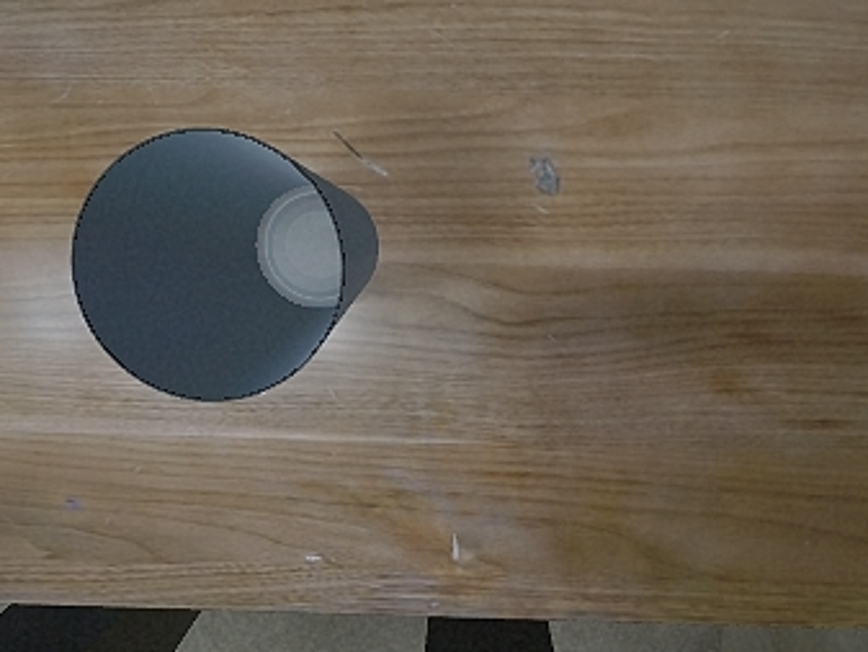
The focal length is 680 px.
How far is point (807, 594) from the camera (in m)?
0.409
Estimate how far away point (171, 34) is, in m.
0.380
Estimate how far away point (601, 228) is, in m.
0.388
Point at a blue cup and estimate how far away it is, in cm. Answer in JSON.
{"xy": [158, 284], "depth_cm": 27.7}
